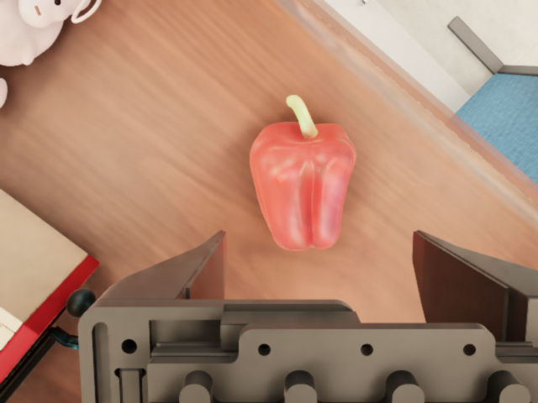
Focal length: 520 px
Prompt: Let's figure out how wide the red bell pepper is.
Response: 0.048 meters

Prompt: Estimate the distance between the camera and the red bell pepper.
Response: 0.243 meters

